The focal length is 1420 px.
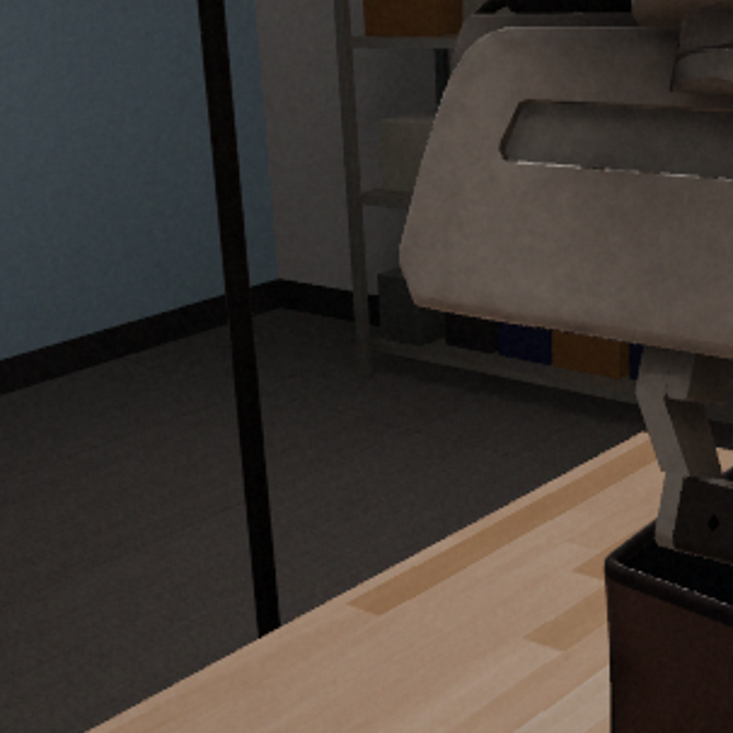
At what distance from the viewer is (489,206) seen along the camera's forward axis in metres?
0.358

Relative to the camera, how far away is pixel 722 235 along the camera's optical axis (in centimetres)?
31.6

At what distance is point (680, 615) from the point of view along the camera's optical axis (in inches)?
21.61

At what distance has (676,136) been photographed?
329 mm

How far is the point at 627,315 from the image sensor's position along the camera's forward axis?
12.99 inches

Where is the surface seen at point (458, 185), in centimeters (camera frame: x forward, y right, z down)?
(36.5, 2.4, -4.6)

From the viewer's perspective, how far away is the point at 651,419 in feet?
1.091

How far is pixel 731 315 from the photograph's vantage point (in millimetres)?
312

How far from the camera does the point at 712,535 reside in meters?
0.321

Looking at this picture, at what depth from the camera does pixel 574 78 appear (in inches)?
13.58

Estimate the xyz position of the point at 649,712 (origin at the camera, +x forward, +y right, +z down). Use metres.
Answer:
(0.577, 0.117, 0.142)

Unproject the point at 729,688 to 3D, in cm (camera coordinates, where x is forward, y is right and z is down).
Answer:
(54.0, 14.0, 12.4)
